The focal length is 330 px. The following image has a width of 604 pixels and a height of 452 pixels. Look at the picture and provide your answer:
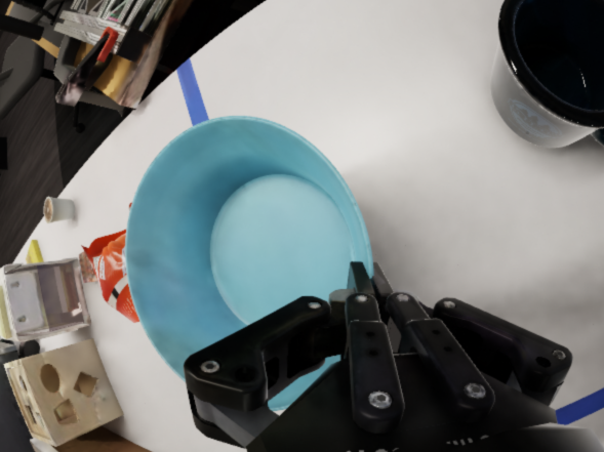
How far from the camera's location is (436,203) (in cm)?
25.3

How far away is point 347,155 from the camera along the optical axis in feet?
0.925

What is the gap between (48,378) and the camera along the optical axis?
44.6cm

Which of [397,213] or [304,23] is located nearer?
[397,213]

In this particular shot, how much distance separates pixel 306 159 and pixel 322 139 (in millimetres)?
120

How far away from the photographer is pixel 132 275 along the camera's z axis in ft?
0.722

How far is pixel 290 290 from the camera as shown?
0.787ft

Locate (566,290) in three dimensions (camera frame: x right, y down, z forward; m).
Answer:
(0.215, 0.052, 0.208)

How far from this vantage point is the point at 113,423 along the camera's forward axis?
0.463m

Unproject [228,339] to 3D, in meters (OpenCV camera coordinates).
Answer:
(-0.022, 0.034, 0.094)

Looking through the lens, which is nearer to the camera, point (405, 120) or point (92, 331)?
point (405, 120)

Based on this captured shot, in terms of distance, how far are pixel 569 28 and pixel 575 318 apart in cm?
22.8

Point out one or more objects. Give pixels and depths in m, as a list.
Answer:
- wooden shape sorter cube (84, 397): 0.396 m
- coffee pod (58, 209): 0.432 m
- white container (30, 314): 0.359 m

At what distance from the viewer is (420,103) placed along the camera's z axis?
0.834 ft

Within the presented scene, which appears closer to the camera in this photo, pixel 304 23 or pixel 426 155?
pixel 426 155

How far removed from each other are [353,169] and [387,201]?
0.131 ft

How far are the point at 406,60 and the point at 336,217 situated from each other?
157 millimetres

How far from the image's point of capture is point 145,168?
1.266ft
